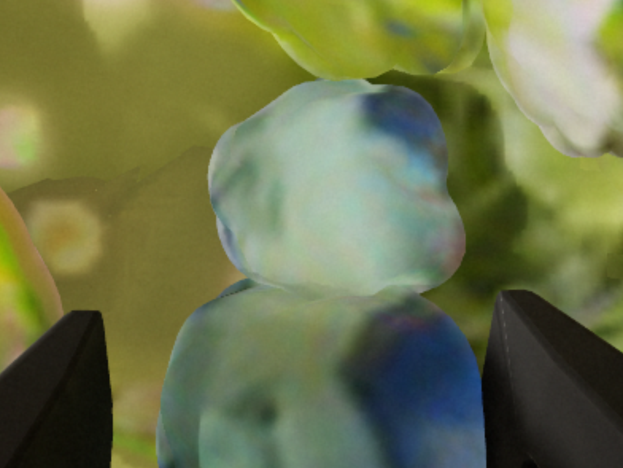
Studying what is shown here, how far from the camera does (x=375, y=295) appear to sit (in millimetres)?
101

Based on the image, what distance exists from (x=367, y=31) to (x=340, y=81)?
1.2 centimetres

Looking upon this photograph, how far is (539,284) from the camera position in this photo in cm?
12.4

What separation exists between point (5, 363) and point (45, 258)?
47 millimetres

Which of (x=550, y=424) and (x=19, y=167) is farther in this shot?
(x=19, y=167)

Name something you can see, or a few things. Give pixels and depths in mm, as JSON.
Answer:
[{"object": "small blue green artificial flower", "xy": [353, 444], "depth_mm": 90}]

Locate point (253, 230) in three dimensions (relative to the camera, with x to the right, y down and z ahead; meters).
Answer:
(-0.006, 0.000, 0.103)

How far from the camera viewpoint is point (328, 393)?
0.092m

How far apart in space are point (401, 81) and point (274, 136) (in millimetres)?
23

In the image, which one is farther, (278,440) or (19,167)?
(19,167)

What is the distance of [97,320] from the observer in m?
0.088

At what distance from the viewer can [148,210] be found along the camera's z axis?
0.400ft

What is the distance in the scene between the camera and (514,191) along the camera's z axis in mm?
121

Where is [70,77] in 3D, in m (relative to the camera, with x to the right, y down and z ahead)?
(-0.030, -0.019, 0.127)

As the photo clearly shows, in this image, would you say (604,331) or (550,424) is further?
(604,331)

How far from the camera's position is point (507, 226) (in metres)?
0.122

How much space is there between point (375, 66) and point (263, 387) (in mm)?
32

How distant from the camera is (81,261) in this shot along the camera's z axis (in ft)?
0.420
